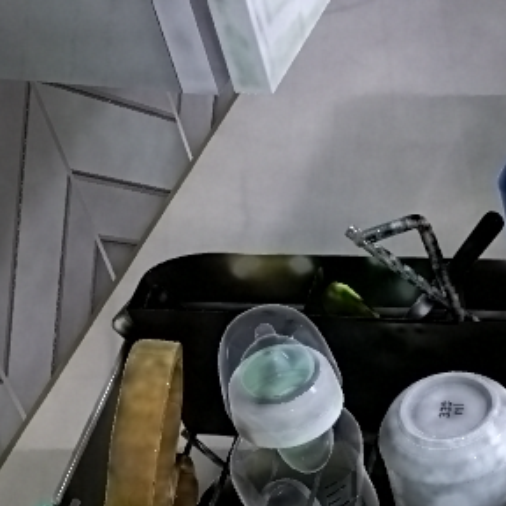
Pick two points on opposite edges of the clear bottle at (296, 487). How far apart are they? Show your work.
Real size ≈ 7.0 cm
Edges: (244, 504), (363, 467)
Apparent size = √((363 - 244)² + (504 - 467)²) = 125 px
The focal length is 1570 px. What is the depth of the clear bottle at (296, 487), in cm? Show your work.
Distance from the camera = focal length × real size / apparent size = 1570 × 7.0 / 125 = 87.9 cm
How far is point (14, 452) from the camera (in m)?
1.109
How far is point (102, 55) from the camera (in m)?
0.721
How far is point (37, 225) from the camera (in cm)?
111.3
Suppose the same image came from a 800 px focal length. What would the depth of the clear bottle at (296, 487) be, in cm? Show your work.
Distance from the camera = focal length × real size / apparent size = 800 × 7.0 / 125 = 44.8 cm
